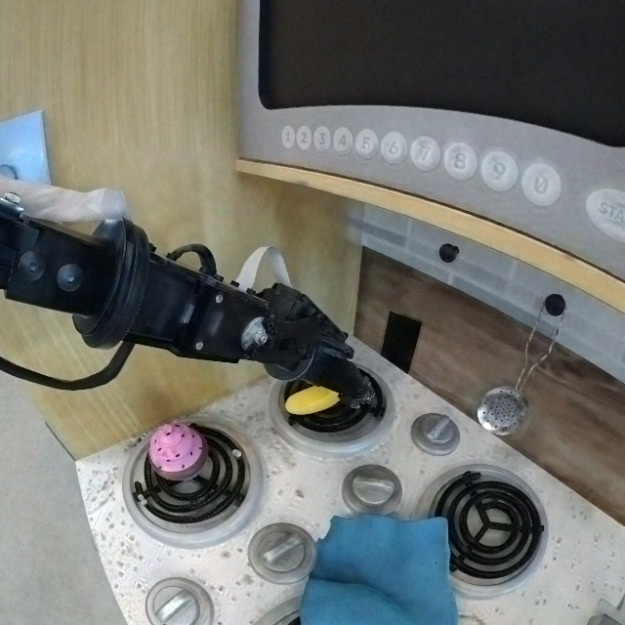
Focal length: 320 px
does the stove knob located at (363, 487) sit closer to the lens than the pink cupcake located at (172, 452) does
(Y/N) N.
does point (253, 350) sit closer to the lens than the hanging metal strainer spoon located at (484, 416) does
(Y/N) Y.
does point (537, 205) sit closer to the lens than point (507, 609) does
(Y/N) Y.
